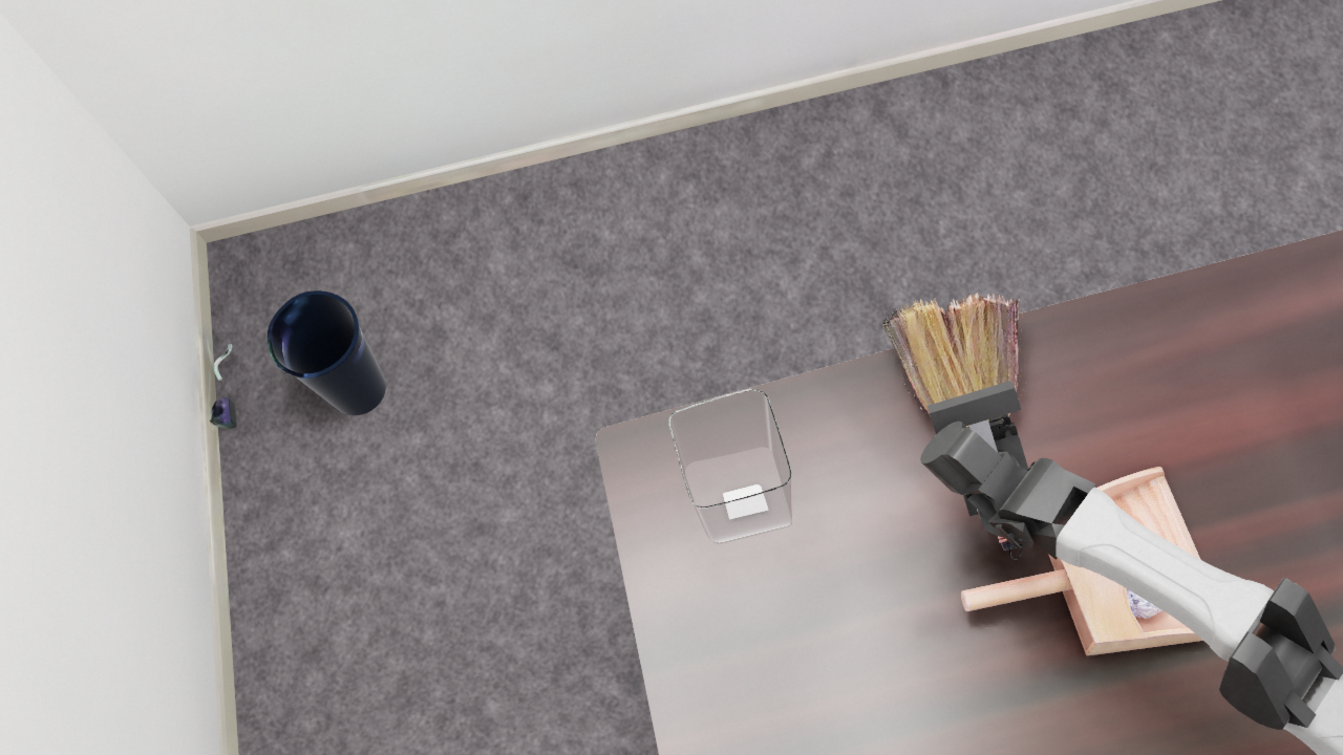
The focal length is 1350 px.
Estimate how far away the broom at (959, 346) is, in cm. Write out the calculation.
Physical size ~ 13.9 cm
Opposite edges: (901, 361), (1017, 333)
Apparent size = sqrt((1017 - 901)**2 + (361 - 333)**2) = 119 px
Distance = focal length * physical size / apparent size = 1350 * 13.9 / 119 = 157.7 cm
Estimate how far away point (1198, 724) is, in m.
1.48
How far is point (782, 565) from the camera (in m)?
1.59
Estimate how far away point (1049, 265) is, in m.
2.49
